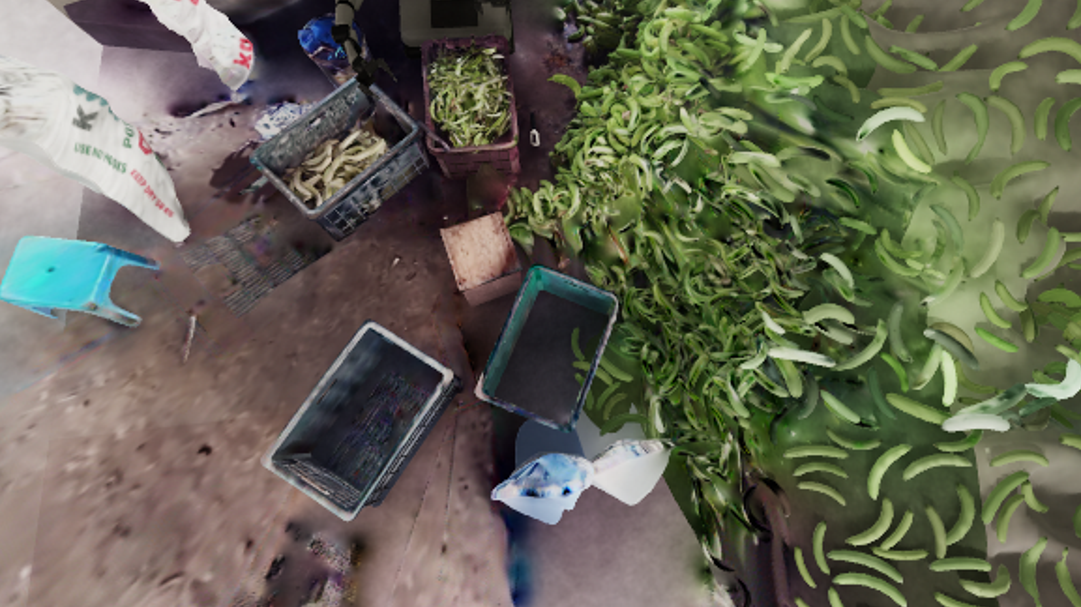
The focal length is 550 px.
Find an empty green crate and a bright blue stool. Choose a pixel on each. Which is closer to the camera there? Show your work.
Empty green crate: at (551, 310), depth ≈ 229.7 cm
Bright blue stool: at (55, 274), depth ≈ 196.5 cm
Compare the depths: 196.5 < 229.7
Closer: bright blue stool
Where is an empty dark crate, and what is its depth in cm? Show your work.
Pixel: (379, 364)
Edge pixels: (313, 387), (413, 456)
Span in pixels = √((413 - 313)² + (456 - 387)²) = 121 px
Real span ≈ 45.9 cm
Depth = focal length × real span / span in pixels = 550 × 45.9 / 121 = 208.6 cm
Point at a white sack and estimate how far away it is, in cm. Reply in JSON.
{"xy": [190, 8], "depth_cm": 205.4}
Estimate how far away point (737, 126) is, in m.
1.88
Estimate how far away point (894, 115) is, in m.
1.84
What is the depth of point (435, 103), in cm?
226.8
